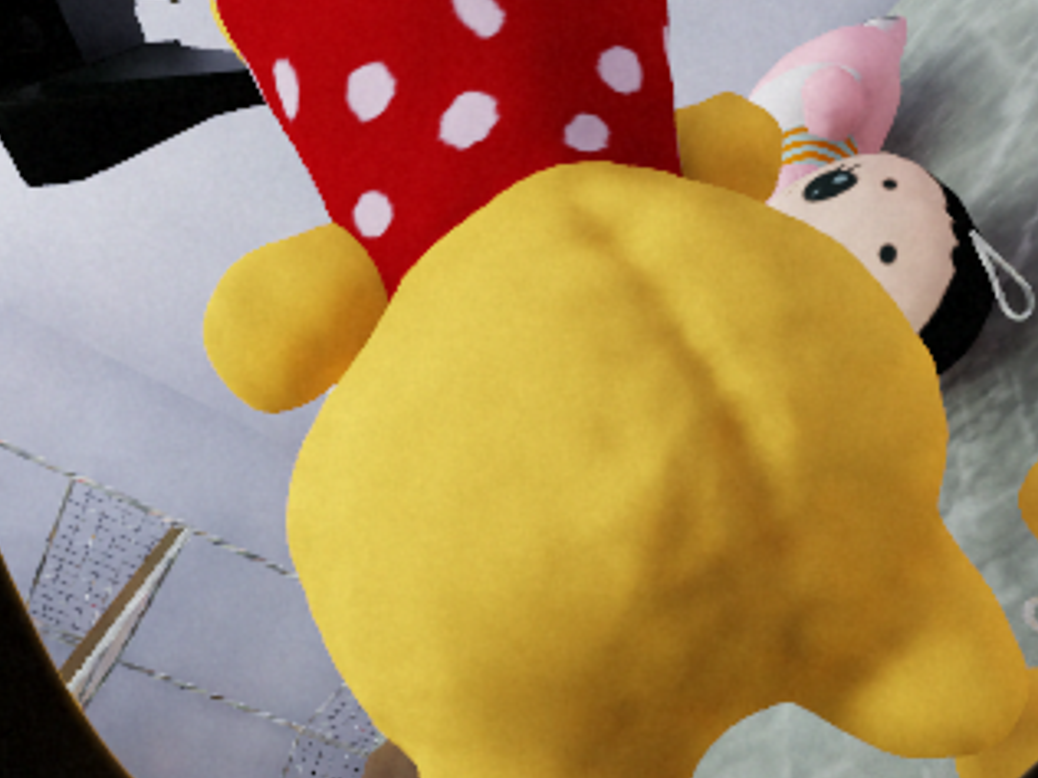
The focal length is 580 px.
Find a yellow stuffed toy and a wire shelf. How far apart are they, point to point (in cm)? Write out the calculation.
Yellow stuffed toy: pixel (540, 622), depth ≈ 6.9 cm
Wire shelf: pixel (159, 553), depth ≈ 36.9 cm
Gap in the image plane ≈ 25.6 cm
Depth gap = 36.9 - 6.9 = 30.0 cm
Distance = √(gap in the image plane² + depth gap²) = √(25.6² + 30.0²) = 39.4 cm
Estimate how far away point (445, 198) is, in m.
0.094
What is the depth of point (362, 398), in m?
0.085
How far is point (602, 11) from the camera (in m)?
0.092
